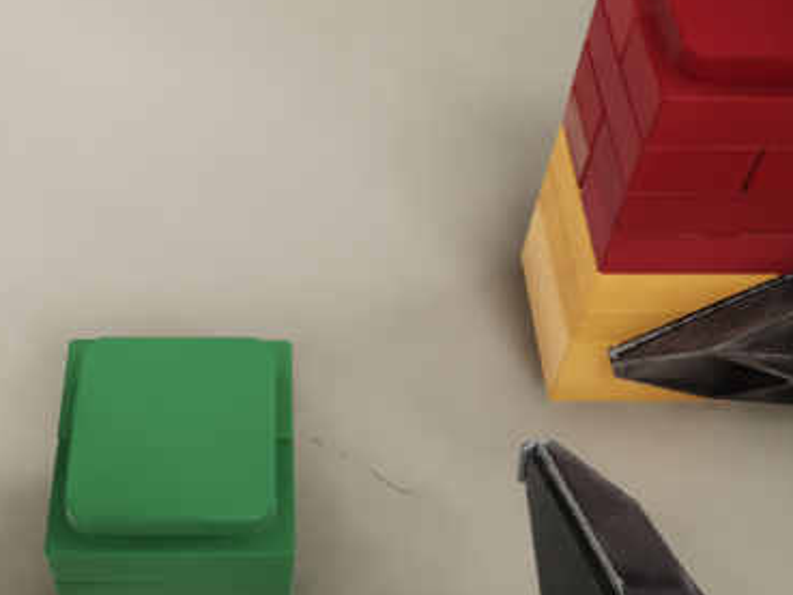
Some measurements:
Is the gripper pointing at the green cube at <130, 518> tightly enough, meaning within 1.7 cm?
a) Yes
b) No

b)

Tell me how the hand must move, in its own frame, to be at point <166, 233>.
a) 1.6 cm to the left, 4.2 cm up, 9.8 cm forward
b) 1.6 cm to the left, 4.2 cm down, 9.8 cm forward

b)

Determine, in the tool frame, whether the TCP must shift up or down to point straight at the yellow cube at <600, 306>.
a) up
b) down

b)

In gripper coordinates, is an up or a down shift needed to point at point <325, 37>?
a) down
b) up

a)

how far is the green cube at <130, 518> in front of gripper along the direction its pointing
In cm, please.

1.2 cm

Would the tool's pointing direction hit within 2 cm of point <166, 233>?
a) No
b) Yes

a)

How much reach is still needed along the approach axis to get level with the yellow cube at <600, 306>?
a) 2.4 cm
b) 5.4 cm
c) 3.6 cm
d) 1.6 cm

b)

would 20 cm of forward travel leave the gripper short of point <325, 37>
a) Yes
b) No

b)

